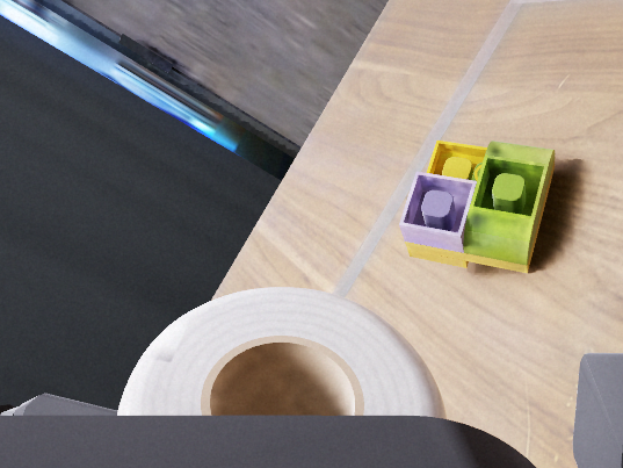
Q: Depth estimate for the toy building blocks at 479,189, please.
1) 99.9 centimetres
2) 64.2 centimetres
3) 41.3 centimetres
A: 3
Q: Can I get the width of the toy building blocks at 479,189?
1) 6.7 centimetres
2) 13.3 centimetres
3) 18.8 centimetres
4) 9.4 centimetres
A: 1
